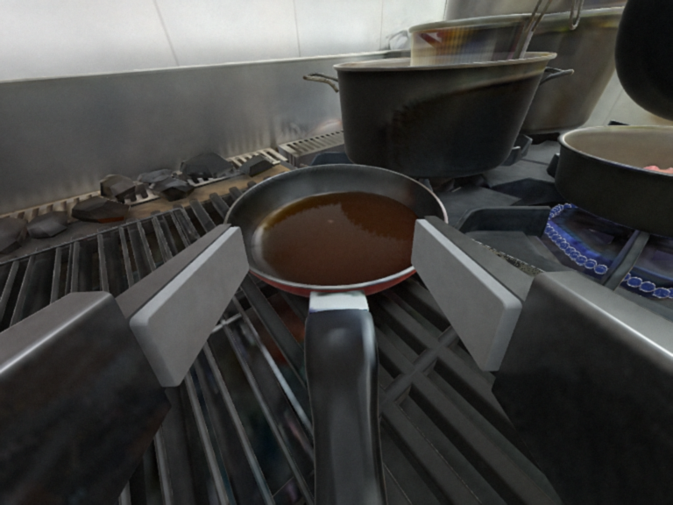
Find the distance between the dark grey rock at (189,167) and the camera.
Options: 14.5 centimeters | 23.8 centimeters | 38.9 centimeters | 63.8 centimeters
38.9 centimeters
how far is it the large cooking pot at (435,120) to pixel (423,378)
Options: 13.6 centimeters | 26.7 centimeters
26.7 centimeters
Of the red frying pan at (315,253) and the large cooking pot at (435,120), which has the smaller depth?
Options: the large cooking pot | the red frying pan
the red frying pan
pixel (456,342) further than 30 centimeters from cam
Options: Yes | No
No
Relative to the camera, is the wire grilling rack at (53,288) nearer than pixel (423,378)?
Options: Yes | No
No
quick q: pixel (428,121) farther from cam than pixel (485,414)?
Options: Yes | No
Yes
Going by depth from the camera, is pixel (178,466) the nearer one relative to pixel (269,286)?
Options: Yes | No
Yes
